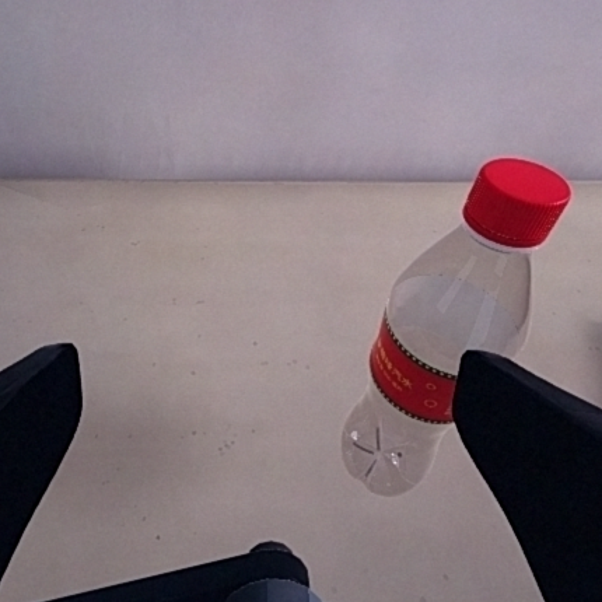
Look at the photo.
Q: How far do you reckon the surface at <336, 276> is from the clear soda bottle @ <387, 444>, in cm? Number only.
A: 20.9
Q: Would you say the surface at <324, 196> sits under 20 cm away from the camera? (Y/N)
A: N.
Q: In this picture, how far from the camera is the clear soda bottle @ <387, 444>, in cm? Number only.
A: 26.6
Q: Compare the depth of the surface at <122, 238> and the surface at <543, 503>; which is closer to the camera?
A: surface at <543, 503>
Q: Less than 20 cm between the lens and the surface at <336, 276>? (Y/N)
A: N.
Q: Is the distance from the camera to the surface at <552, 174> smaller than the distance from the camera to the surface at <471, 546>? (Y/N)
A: Y.
